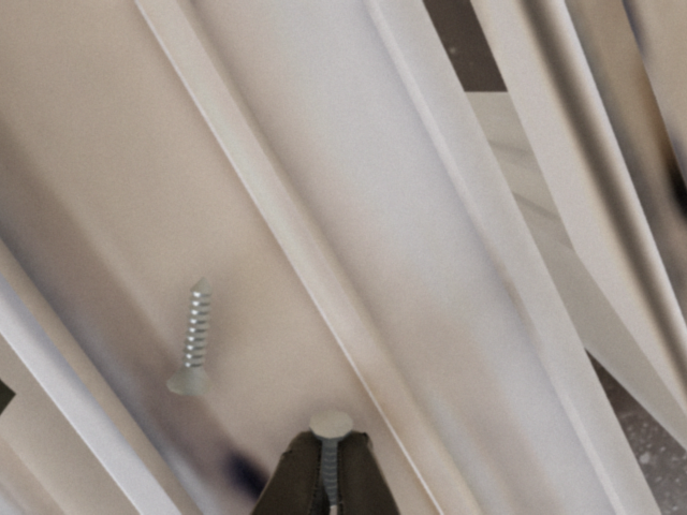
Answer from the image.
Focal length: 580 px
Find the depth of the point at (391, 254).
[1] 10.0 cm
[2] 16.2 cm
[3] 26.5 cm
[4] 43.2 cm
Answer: 1
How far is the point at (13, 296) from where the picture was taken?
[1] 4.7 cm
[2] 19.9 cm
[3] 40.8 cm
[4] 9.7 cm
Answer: 4
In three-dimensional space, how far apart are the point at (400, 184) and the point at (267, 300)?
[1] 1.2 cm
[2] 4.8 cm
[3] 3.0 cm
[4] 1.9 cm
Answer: 3
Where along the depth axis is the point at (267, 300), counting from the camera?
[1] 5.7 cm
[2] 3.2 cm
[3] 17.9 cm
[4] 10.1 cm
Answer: 4
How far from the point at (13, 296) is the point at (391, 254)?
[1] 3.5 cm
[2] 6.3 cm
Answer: 2
